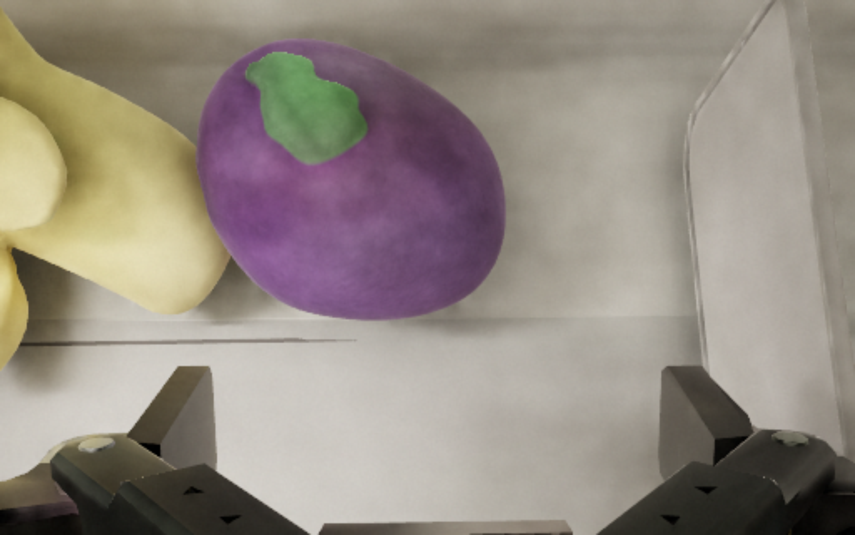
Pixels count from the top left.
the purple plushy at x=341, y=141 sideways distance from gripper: left 2.2 cm
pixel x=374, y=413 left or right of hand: left
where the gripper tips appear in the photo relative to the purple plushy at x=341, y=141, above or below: below
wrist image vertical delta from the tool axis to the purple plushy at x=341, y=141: up 4.6 cm
